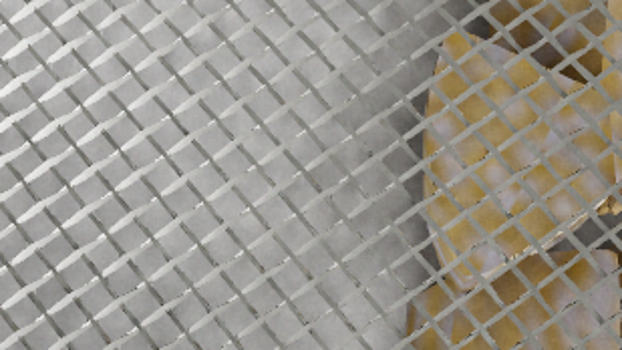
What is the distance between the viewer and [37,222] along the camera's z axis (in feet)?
0.410

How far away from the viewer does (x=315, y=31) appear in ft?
0.426

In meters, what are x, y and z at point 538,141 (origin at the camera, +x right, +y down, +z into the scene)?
(0.025, -0.004, 0.097)

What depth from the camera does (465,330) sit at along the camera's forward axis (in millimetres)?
106

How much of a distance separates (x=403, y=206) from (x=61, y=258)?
48mm

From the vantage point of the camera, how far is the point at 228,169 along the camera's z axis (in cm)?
12.5

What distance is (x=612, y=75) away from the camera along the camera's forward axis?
10.1cm

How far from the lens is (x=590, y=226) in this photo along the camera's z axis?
0.118 metres

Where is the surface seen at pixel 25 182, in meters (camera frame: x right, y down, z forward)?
(-0.022, 0.001, 0.069)

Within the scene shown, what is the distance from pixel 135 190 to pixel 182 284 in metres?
0.015

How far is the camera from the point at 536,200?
2.57 inches

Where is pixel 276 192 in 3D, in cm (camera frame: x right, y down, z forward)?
(-0.3, 0.1, 6.8)

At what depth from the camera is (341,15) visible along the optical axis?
13.0 centimetres

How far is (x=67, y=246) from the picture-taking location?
12.4 centimetres
